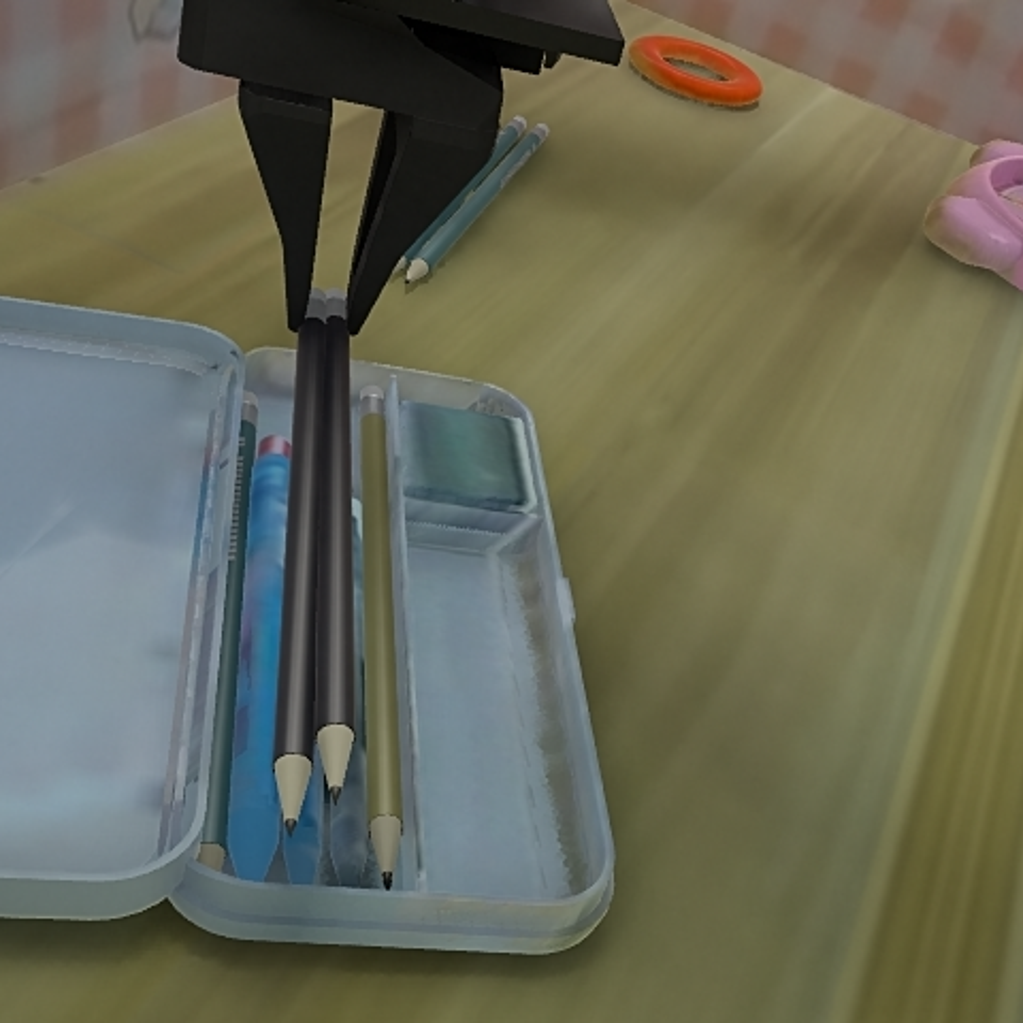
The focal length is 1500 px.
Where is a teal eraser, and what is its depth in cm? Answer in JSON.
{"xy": [482, 465], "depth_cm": 42.7}
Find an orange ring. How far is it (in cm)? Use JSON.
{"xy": [653, 50], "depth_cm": 80.9}
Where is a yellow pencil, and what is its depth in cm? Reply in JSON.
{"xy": [376, 625], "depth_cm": 36.2}
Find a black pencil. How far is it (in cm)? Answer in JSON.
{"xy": [333, 523], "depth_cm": 32.2}
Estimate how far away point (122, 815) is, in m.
0.30
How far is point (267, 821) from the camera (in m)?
0.31
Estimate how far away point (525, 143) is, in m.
0.66
